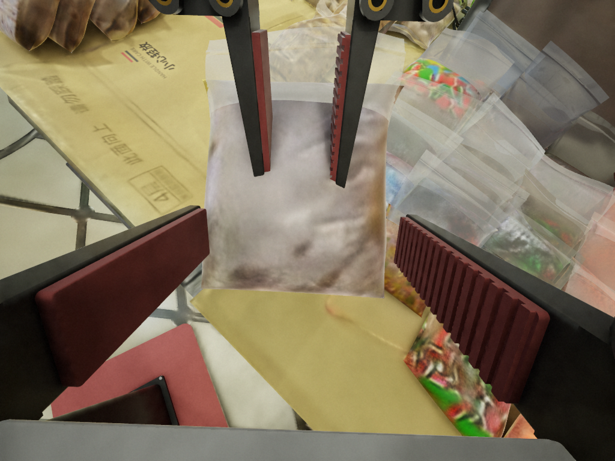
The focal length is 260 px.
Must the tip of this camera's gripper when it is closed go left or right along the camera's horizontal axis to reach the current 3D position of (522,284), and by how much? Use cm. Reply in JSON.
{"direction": "right", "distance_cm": 4.6}

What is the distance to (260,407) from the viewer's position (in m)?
0.98

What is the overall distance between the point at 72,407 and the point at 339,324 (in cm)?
108.9

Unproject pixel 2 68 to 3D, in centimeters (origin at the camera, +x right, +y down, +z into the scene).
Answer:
(-49.4, -26.3, 41.5)

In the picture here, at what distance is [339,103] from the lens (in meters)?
0.11

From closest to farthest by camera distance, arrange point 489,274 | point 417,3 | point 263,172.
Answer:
1. point 489,274
2. point 417,3
3. point 263,172

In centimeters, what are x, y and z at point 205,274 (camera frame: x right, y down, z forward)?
(-6.0, 2.6, 15.1)

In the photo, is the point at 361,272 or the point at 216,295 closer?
the point at 361,272

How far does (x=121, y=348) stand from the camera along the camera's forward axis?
0.99m

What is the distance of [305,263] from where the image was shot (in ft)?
0.44

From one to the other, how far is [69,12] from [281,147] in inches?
23.13

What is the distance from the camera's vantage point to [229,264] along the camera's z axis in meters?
0.14

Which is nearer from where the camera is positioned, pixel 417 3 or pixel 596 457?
pixel 596 457

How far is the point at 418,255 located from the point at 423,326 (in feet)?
1.00

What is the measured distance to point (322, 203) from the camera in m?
0.13

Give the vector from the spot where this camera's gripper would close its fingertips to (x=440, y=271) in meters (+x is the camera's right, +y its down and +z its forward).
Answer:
(0.041, 0.013, -0.050)

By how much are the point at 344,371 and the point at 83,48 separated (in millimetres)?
706

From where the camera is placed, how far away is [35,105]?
397 mm

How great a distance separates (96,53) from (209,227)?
580 millimetres

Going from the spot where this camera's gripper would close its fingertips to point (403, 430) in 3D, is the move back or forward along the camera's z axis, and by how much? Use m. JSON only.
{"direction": "forward", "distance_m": 0.173}

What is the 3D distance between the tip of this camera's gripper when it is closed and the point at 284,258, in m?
0.02

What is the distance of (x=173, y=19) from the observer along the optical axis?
1.778ft

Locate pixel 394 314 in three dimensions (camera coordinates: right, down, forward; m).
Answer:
(0.118, 0.115, 0.350)

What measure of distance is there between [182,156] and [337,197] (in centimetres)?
38.3

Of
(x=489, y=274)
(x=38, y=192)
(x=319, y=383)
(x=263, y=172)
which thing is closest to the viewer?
(x=489, y=274)

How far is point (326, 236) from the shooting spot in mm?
131

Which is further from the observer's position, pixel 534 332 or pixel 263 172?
pixel 263 172
